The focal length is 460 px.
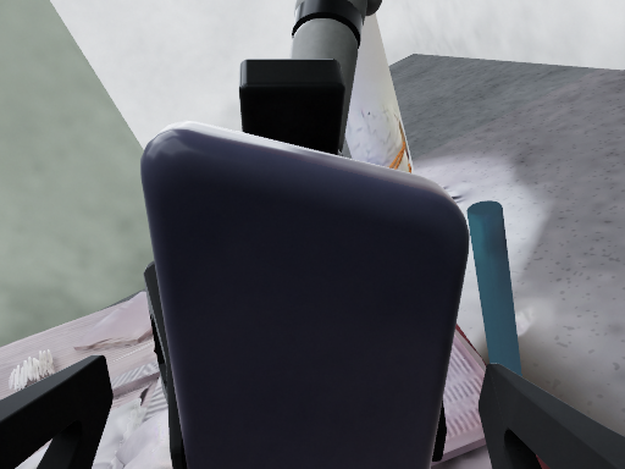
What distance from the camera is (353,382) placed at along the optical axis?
0.127m

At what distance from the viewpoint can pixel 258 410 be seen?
0.131m

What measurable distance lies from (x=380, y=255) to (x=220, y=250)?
3.8 centimetres

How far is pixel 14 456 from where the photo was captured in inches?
3.03

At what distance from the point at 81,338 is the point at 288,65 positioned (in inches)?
30.64

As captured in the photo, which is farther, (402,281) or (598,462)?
(402,281)

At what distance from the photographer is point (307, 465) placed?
0.140 metres

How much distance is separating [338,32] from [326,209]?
0.337m

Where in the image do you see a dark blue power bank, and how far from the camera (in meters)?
[337, 360], 0.124 meters

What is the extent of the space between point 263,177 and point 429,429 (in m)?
0.088

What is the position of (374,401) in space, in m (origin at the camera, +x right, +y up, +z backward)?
(0.017, -0.047, -0.130)

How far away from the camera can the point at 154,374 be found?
60.1cm

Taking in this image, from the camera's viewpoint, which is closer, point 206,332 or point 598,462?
point 598,462

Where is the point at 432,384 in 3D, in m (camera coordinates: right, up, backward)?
(0.033, -0.041, -0.127)

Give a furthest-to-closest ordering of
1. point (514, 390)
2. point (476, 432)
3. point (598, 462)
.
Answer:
1. point (476, 432)
2. point (514, 390)
3. point (598, 462)

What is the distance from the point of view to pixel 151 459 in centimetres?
39.5

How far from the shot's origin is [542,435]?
0.084 meters

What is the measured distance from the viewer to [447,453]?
33.5 cm
